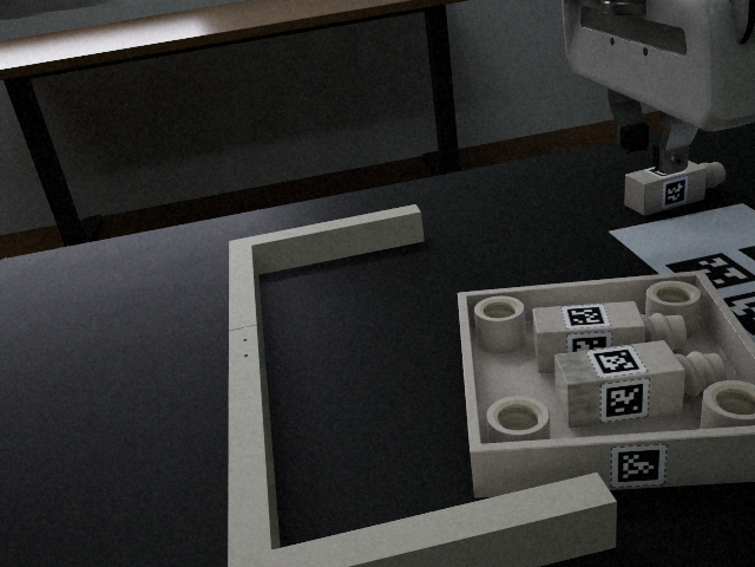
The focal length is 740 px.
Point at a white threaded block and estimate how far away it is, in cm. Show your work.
Position in the image: (645, 188)
Opposite edges: (625, 197), (725, 172)
Apparent span = √((725 − 625)² + (197 − 172)²) = 103 px
True span ≈ 9.1 cm
Depth = focal length × true span ÷ apparent span = 740 × 9.1 ÷ 103 = 65.4 cm
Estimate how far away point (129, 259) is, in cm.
71.7
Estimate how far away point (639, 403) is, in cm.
39.8
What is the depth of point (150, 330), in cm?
58.5
